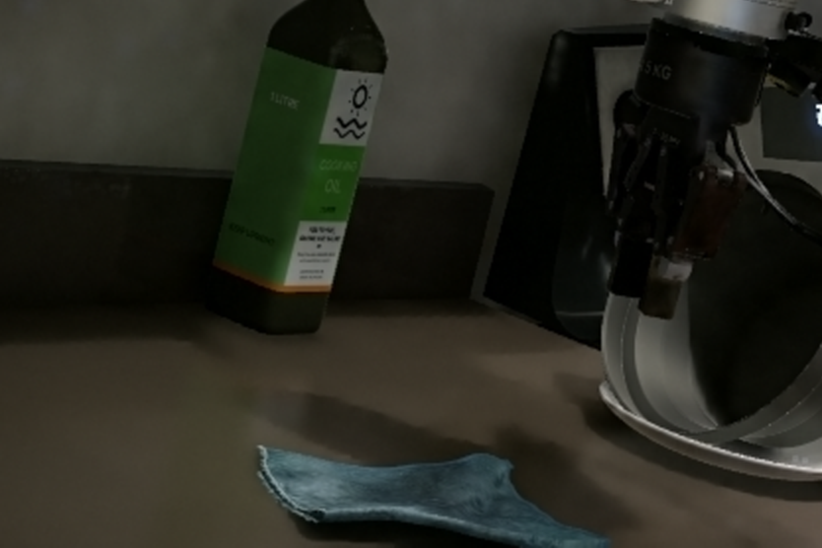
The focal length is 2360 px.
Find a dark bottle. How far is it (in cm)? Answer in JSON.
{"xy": [316, 73], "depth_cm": 174.8}
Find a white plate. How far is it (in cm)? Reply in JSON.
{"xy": [805, 458], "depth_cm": 178.2}
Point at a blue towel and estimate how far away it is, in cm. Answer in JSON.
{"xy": [493, 515], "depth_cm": 144.5}
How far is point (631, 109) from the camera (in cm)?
206.8
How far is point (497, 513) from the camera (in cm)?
145.0
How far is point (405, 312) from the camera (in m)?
1.99
